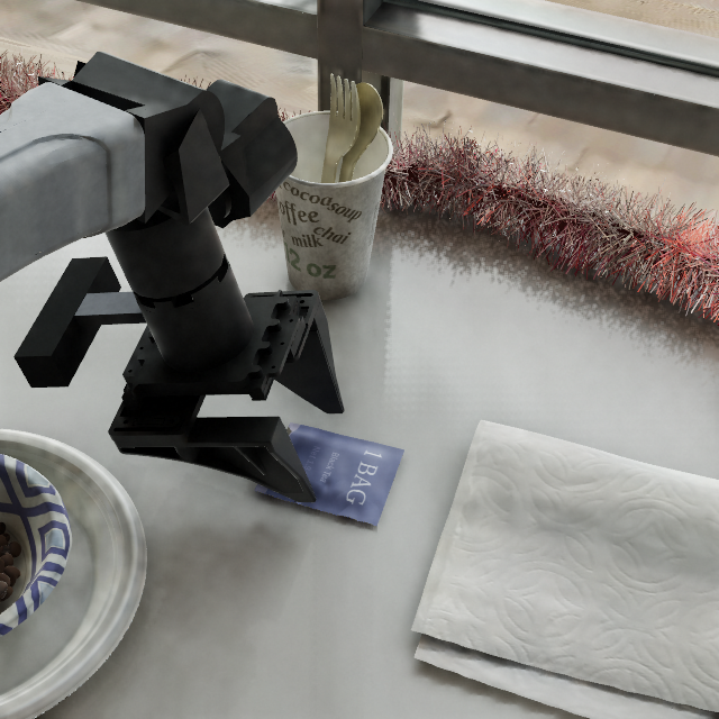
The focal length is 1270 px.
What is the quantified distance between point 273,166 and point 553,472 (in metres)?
0.25

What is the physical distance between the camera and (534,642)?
0.72 metres

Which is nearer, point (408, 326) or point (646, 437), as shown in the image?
point (646, 437)

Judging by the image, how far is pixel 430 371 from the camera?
2.887 ft

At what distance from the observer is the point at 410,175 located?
39.41 inches

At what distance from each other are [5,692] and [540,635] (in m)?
0.30

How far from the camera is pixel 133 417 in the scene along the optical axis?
2.440 feet

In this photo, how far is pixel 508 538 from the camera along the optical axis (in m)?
0.76

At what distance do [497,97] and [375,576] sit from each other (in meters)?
0.51

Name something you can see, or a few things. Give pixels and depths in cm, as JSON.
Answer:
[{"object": "beige fork", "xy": [342, 133], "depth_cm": 89.5}, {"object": "patterned paper bowl", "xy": [20, 506], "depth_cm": 75.6}, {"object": "red tinsel garland", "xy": [421, 180], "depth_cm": 99.6}]

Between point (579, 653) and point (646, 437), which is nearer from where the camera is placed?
point (579, 653)

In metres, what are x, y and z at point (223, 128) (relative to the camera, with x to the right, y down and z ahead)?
(-0.070, -0.119, 0.653)

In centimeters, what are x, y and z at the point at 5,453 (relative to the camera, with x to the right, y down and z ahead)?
(-22.1, 5.9, 79.4)

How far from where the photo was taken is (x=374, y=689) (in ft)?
2.29

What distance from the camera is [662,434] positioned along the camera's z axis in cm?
84.2

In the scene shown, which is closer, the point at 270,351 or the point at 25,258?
the point at 25,258

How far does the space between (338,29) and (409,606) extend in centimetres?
57.8

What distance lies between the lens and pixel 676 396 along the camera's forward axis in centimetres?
86.9
